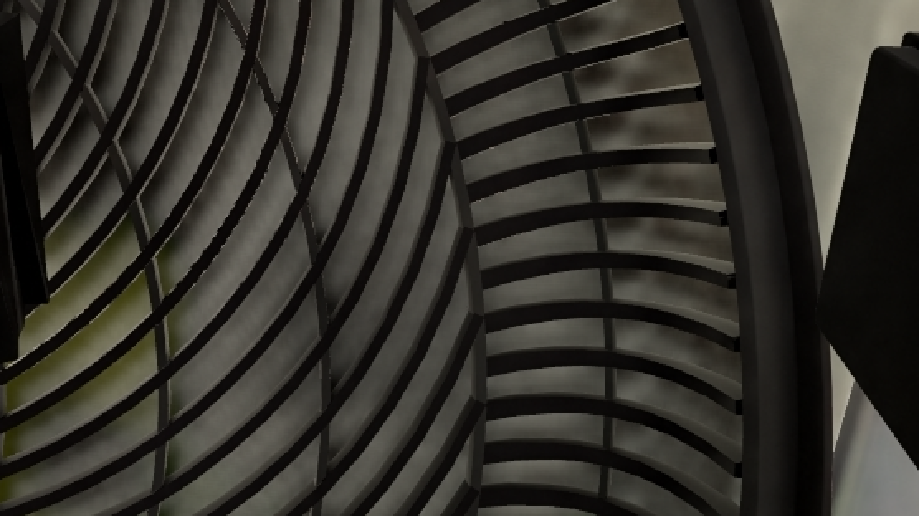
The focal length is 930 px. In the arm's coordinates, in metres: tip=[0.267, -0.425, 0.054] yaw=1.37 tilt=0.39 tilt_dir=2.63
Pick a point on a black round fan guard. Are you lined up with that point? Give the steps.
Black round fan guard: at (790, 384)
Where the gripper would land: (357, 150)
Error right in the image ≈ 0.074 m
Error up in the image ≈ -0.037 m
Image right, in the arm's axes = (cos(yaw), sin(yaw)) = (cos(1.37), sin(1.37)) = (0.199, 0.980)
Image up, in the arm's axes = (-sin(yaw), cos(yaw)) = (-0.980, 0.199)
Move = error right * image right + error up * image up = 0.074 * (0.199, 0.980) + (-0.037) * (-0.980, 0.199) = (0.051, 0.065) m
Goal = tip + move = (0.267, -0.425) + (0.051, 0.065) = (0.318, -0.360) m
Length of the move = sqrt(0.051^2 + 0.065^2) = 0.083 m
Lined up (within 0.02 m)? 0.083 >= 0.02, so no
